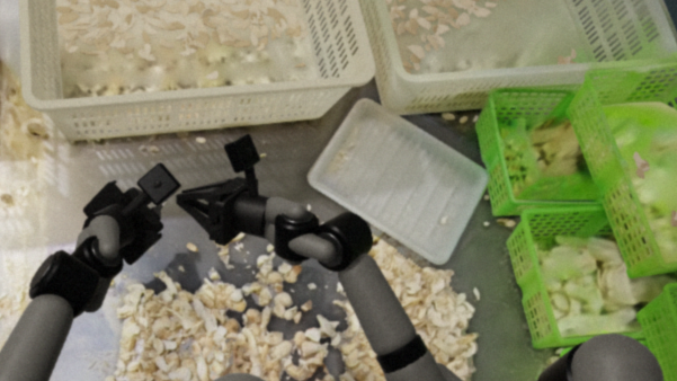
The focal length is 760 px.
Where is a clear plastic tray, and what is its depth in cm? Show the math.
Location: (402, 186)
Edges: (333, 136), (468, 222)
Size in the image = sqrt((468 - 333)**2 + (222 - 136)**2) = 160 px
Actual size ~ 26.7 cm
Distance from the camera = focal length * actual size / size in the image = 760 * 26.7 / 160 = 126.8 cm
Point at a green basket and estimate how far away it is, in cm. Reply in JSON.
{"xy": [614, 169], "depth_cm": 119.0}
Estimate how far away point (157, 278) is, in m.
1.169
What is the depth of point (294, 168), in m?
1.289
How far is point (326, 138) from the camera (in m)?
1.325
